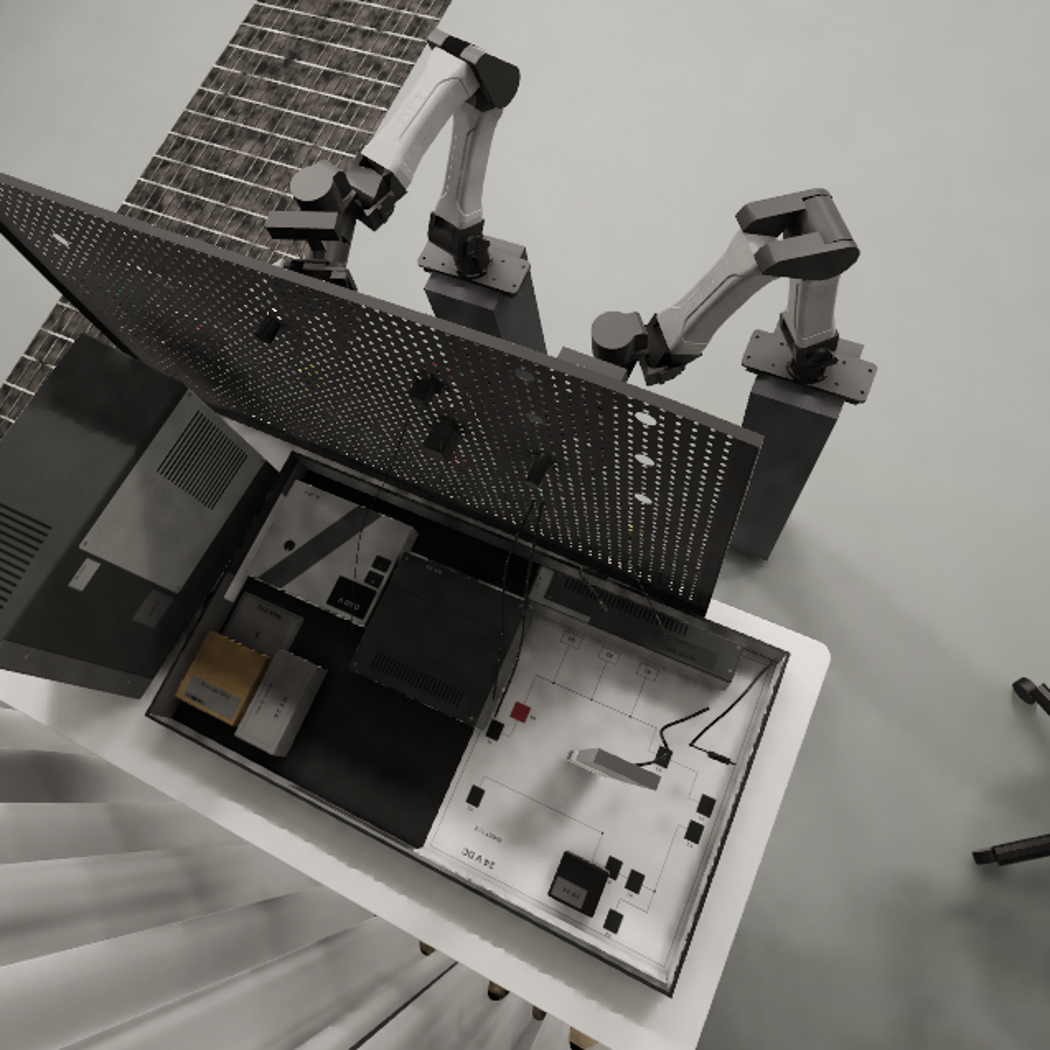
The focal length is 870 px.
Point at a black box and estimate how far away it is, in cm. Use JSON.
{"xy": [582, 894], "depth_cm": 114.6}
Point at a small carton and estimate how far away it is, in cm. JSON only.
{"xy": [223, 681], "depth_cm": 131.6}
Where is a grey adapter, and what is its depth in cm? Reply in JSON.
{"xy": [300, 686], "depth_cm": 128.9}
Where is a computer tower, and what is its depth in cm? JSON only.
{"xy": [35, 534], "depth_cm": 110.3}
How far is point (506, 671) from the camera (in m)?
1.27
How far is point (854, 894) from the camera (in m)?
1.86
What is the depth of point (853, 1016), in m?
1.79
